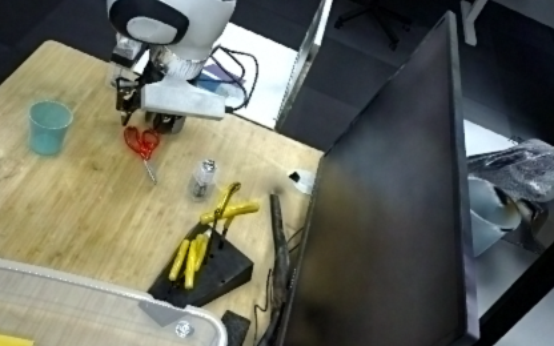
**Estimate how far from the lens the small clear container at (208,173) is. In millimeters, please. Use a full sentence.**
In camera coordinates, the small clear container at (208,173) has a depth of 1216 millimetres.

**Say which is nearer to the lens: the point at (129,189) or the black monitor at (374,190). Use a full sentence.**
Depth-wise, of the point at (129,189) and the black monitor at (374,190), the nearer is the black monitor at (374,190).

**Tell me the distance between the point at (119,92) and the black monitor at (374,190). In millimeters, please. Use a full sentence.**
The segment joining the point at (119,92) and the black monitor at (374,190) has a length of 448 millimetres.

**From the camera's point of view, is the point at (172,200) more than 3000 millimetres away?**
no

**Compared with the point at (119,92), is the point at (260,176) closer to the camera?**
no

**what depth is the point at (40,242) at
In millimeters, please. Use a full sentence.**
The depth at the point at (40,242) is 1073 millimetres.

